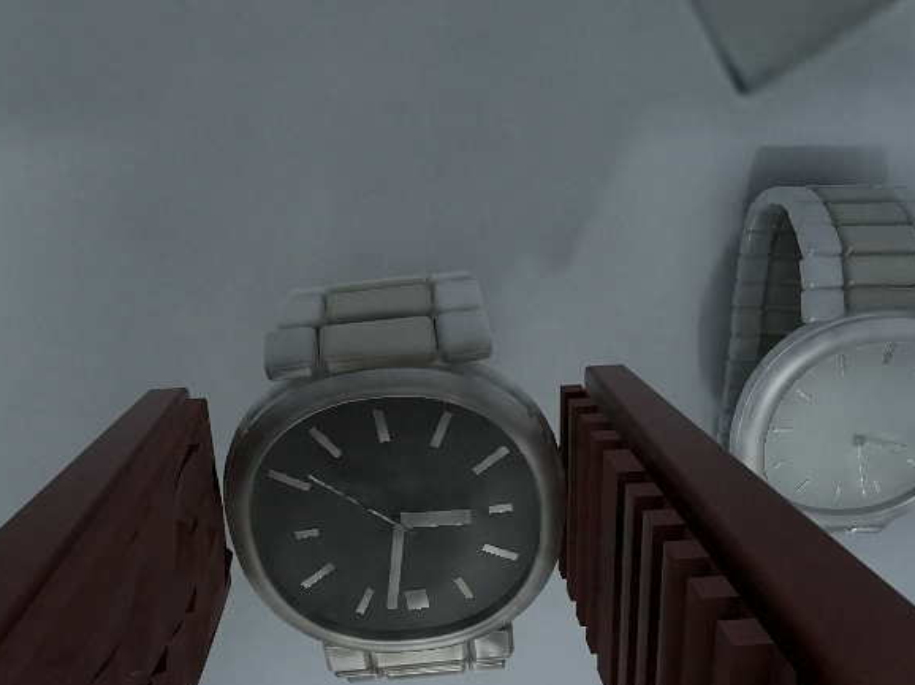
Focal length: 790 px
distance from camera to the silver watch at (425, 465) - 7 cm
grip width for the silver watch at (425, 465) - 3 cm
